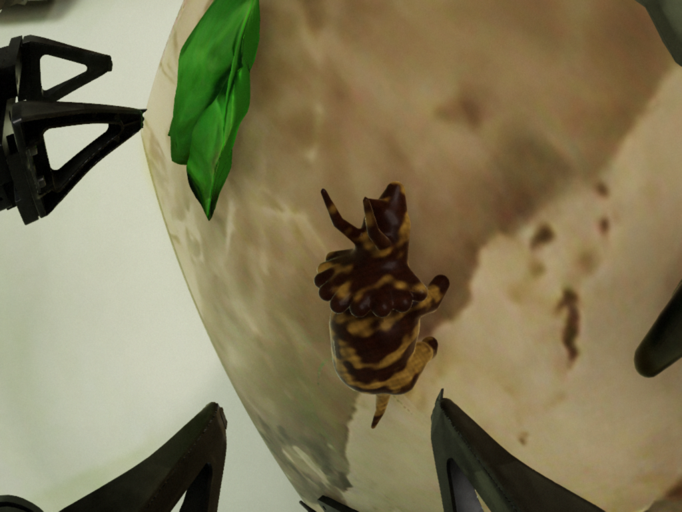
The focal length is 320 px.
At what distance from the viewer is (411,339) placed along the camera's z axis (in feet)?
0.403

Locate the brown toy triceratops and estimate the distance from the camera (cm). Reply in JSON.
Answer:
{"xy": [363, 274], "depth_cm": 11.5}

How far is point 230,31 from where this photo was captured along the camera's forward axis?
0.140 m

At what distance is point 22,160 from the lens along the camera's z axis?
0.289 ft

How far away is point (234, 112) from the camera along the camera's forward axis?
16.9 centimetres

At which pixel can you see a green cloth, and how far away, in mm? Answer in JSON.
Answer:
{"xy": [215, 79], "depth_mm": 164}

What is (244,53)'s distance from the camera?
163 mm

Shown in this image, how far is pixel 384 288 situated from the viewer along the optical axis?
109mm

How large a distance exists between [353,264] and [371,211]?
0.097 feet

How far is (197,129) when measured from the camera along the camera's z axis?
17.9 cm

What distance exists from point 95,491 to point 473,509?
0.318ft

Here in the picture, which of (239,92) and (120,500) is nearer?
(120,500)

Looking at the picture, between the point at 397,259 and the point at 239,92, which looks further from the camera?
the point at 239,92

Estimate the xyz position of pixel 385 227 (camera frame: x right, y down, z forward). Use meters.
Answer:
(0.016, -0.010, 0.113)

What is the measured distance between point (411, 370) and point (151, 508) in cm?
11.2

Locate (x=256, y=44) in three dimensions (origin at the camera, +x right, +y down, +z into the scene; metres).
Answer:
(-0.056, -0.140, 0.174)

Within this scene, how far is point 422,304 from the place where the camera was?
4.78 inches

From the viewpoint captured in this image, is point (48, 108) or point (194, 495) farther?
point (48, 108)

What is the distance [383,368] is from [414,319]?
2.3 cm
